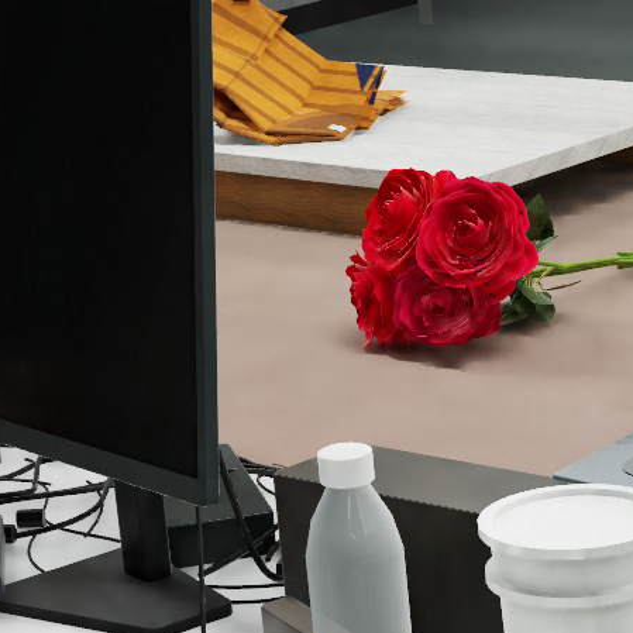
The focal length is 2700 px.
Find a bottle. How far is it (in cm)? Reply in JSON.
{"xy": [377, 605], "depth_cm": 154.5}
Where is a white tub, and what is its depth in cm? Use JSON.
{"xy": [547, 549], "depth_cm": 147.1}
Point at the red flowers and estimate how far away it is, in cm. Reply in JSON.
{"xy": [415, 230], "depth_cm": 233.0}
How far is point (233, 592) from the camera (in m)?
1.83
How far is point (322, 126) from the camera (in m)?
2.92
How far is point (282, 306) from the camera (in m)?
2.56
